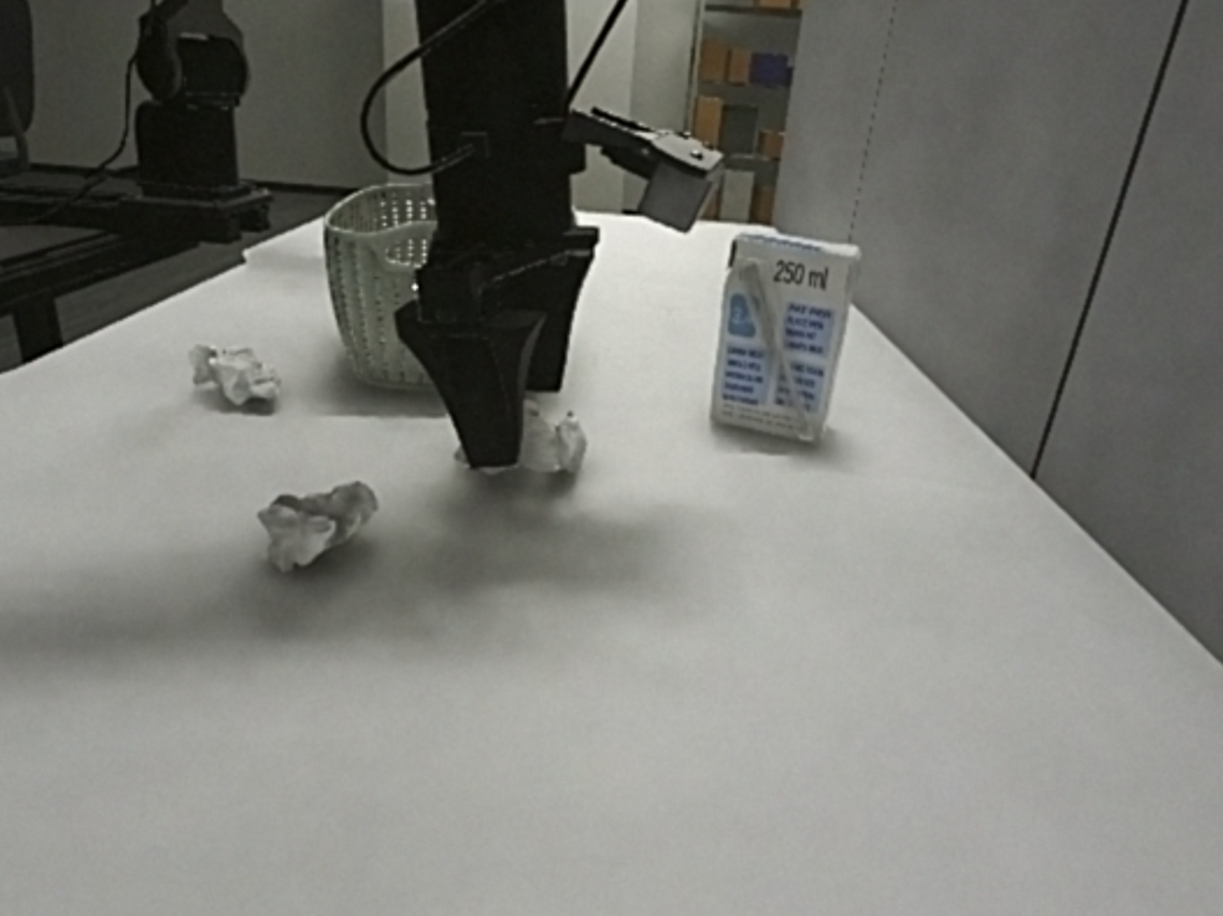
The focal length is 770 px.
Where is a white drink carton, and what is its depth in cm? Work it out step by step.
Pixel: (794, 384)
Edge pixels: (761, 429), (799, 237)
Span in pixels = sqrt((799 - 761)^2 + (429 - 237)^2) = 196 px
Real span ≈ 10.9 cm
Depth = focal length * real span / span in pixels = 770 * 10.9 / 196 = 42.8 cm
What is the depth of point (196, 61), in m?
0.786
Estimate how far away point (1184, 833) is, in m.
0.212
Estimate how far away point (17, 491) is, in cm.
33.0
